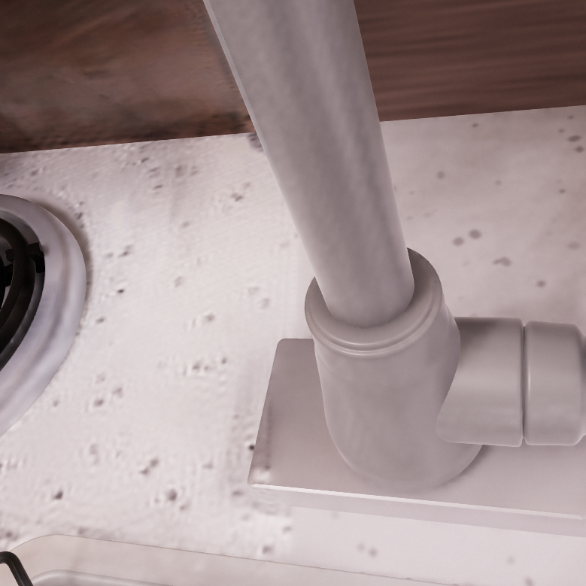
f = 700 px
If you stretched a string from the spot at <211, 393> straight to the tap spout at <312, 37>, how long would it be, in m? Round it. About 0.16 m
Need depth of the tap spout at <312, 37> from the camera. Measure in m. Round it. About 0.09 m
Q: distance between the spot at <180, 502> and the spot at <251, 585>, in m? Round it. About 0.04 m
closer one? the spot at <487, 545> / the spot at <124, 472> The spot at <487, 545>
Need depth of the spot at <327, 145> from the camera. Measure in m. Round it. About 0.10 m
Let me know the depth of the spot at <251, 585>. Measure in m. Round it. About 0.19 m
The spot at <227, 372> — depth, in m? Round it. About 0.23 m
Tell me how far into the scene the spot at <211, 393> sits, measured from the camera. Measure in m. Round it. About 0.23 m
